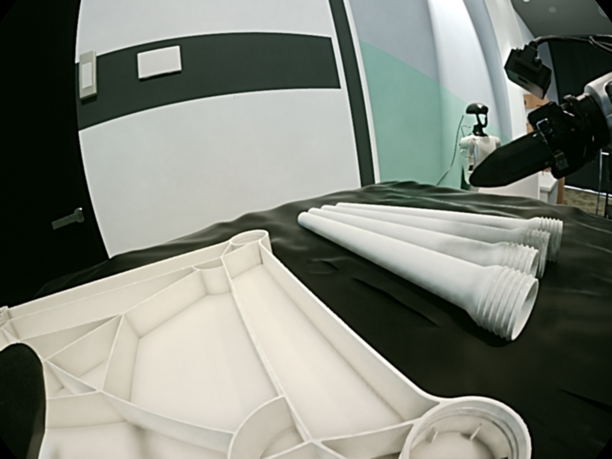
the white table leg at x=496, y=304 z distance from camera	5 inches
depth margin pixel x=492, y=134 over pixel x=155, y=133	34 inches
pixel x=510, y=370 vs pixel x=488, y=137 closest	Pixel x=510, y=370
